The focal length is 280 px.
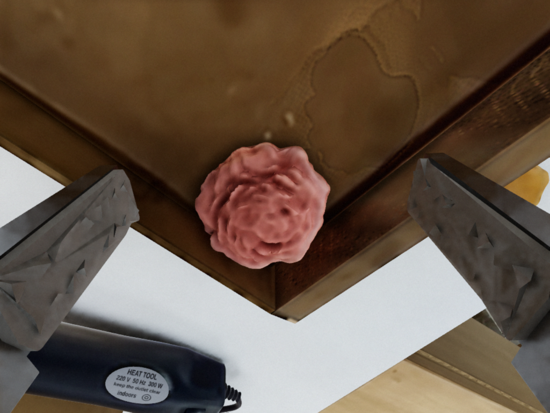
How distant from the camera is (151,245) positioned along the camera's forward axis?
0.185 meters

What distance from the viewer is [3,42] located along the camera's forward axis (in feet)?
0.320

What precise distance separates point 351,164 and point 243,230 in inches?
2.13

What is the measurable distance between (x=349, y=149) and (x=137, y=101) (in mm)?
86

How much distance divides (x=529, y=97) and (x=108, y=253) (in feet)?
0.451

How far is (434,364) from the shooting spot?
0.280m

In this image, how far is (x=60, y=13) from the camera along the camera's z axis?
93mm

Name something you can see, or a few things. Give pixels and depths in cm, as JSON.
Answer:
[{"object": "pink peony", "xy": [284, 206], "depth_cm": 10.6}]

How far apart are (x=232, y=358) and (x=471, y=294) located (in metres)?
0.200

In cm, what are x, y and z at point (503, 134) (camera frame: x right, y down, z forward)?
(7.7, -2.5, 9.6)

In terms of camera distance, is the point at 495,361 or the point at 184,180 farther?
the point at 495,361

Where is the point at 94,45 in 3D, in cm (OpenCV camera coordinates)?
(-6.3, -5.6, 9.8)

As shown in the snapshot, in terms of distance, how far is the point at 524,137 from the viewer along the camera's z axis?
3.53 inches

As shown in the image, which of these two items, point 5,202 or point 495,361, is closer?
point 5,202

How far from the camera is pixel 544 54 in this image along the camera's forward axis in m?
0.103

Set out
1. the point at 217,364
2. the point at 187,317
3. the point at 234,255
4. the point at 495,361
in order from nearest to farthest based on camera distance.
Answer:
the point at 234,255 < the point at 187,317 < the point at 217,364 < the point at 495,361

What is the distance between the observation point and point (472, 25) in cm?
9.6

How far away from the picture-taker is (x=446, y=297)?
8.32 inches
